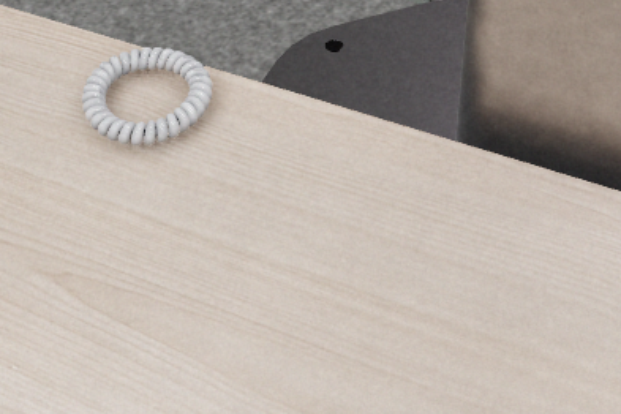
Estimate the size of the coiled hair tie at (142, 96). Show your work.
Actual size ≈ 5.2 cm
Edge pixels: (85, 113), (209, 78)
Apparent size = √((209 − 85)² + (113 − 78)²) = 129 px
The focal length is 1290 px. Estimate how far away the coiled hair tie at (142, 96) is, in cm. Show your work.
Depth = focal length × actual size ÷ apparent size = 1290 × 5.2 ÷ 129 = 52.0 cm
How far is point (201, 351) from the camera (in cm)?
44.2
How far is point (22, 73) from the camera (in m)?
0.546
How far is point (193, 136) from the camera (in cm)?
51.7
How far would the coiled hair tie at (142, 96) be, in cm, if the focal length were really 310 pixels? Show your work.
Depth = focal length × actual size ÷ apparent size = 310 × 5.2 ÷ 129 = 12.5 cm
